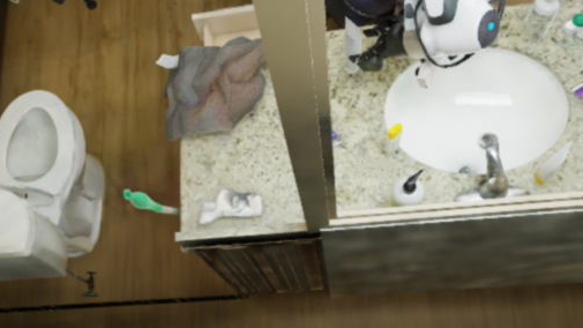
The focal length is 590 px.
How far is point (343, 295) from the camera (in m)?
2.145
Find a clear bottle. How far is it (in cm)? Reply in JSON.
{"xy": [535, 25], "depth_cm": 139.2}
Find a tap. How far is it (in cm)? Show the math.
Pixel: (500, 181)
Opposite edges: (495, 145), (498, 196)
Apparent size = √((498 − 495)² + (196 − 145)²) = 51 px
Physical size ≈ 11.2 cm
Distance from the camera = focal length × physical size / apparent size = 590 × 11.2 / 51 = 129.6 cm
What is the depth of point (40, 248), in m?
1.722
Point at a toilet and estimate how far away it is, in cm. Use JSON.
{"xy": [65, 135], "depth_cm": 213.1}
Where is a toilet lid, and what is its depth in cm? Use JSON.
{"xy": [49, 199], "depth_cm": 195.5}
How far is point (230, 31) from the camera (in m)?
1.797
